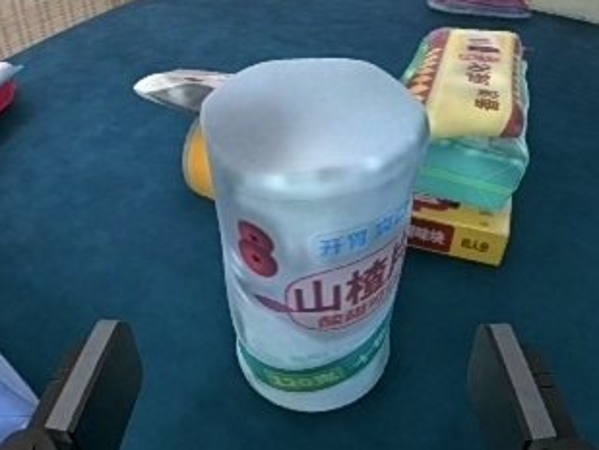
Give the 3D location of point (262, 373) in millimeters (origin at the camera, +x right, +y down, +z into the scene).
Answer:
(-14, 54, 179)

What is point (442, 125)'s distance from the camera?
0.223m

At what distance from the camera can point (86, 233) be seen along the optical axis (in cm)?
27.3

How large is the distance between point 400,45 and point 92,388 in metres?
0.421

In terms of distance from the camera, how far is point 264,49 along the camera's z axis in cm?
44.1

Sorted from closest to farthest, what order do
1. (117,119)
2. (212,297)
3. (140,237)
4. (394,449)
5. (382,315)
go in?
(382,315), (394,449), (212,297), (140,237), (117,119)

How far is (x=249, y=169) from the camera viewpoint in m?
0.109

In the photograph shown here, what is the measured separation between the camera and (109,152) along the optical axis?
33.0cm

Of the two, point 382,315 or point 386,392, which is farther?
point 386,392

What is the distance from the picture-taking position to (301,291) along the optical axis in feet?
0.433

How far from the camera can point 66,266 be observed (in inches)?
10.03

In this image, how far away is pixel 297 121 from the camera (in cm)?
11.9

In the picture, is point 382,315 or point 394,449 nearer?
point 382,315

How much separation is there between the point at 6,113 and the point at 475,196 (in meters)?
0.377

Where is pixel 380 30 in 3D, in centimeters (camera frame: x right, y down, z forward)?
(8.0, -19.2, 47.0)

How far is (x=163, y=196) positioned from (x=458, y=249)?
170 mm

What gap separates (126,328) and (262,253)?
3.9 cm

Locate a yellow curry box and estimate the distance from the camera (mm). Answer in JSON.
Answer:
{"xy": [441, 214], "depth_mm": 242}
